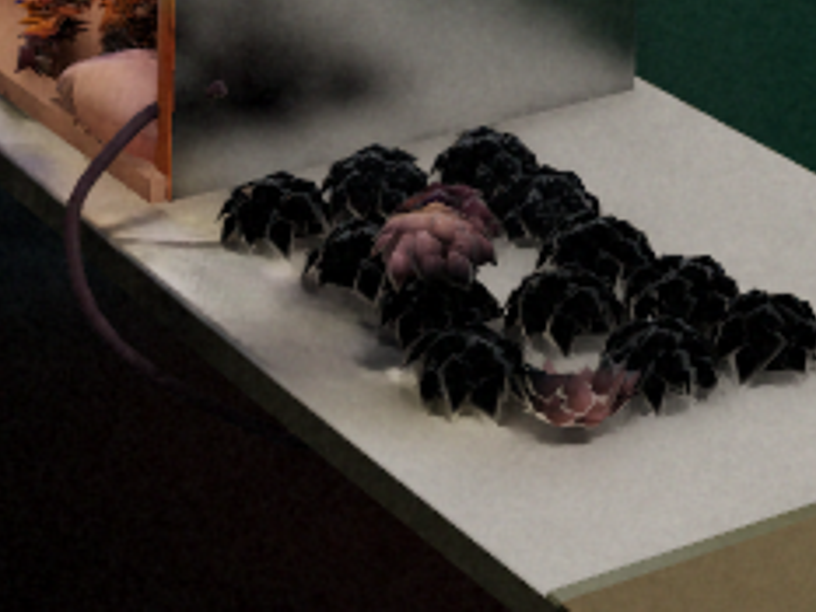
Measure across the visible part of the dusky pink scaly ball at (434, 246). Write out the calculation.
Physical span ≈ 6.1 cm
Edge pixels: (371, 250), (493, 244)
Apparent span = sqrt((493 - 371)^2 + (250 - 244)^2) = 122 px
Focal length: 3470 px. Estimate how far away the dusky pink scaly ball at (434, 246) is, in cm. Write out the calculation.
Depth = focal length * physical span / apparent span = 3470 * 6.1 / 122 = 173.5 cm
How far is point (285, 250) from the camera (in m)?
1.804
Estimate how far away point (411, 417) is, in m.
1.646
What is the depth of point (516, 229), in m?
1.827
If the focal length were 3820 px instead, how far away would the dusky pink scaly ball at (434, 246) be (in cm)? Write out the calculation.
Depth = focal length * physical span / apparent span = 3820 * 6.1 / 122 = 191.0 cm
